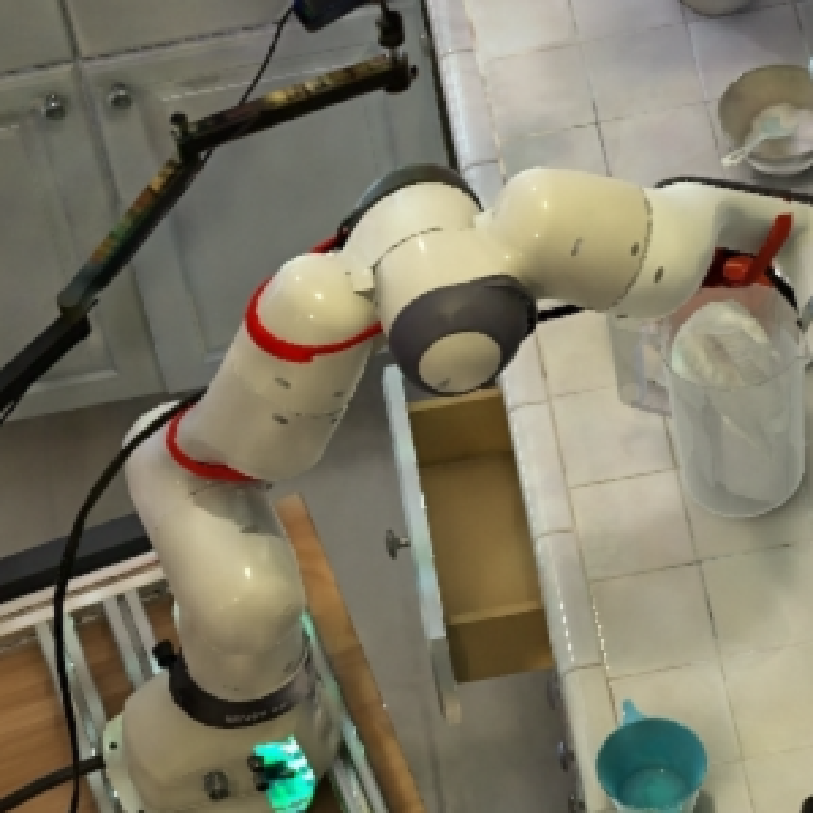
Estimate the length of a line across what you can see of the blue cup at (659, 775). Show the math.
Real span: about 10.0 cm
Edges: (601, 748), (698, 794)
Apparent span = sqrt((698 - 601)^2 + (794 - 748)^2) = 107 px
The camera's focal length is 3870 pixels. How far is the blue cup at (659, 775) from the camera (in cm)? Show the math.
Depth = focal length * real span / apparent span = 3870 * 10.0 / 107 = 361.7 cm
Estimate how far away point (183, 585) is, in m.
3.31
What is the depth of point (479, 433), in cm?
390.6
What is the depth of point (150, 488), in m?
3.36
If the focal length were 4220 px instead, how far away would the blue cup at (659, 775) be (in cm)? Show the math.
Depth = focal length * real span / apparent span = 4220 * 10.0 / 107 = 394.4 cm
